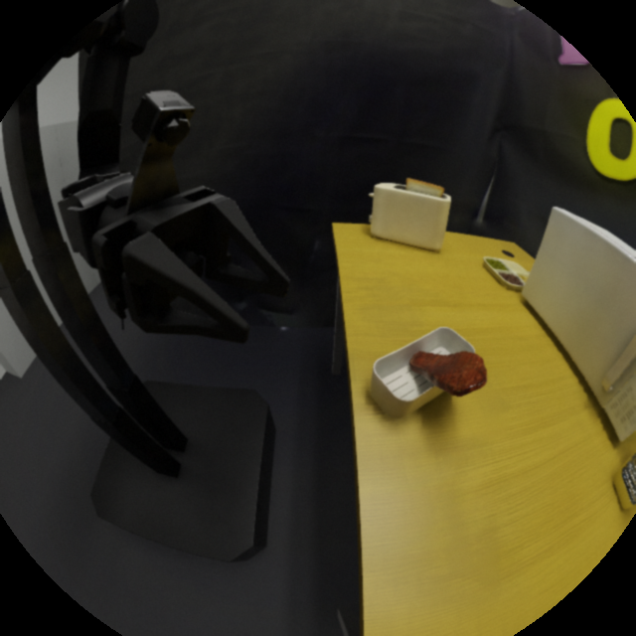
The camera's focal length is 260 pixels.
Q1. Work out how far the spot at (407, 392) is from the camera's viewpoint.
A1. Approximately 30.7cm.

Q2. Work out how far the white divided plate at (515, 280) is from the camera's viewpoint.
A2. Approximately 56.0cm.

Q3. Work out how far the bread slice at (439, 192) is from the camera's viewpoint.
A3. Approximately 59.7cm.

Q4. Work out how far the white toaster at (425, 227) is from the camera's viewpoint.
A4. Approximately 64.9cm.

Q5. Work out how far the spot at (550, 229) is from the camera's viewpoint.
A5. Approximately 37.3cm.

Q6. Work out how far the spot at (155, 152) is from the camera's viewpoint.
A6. Approximately 10.5cm.

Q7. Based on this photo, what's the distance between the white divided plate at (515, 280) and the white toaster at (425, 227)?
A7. Approximately 30.0cm.

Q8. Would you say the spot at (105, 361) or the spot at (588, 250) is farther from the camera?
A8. The spot at (105, 361).

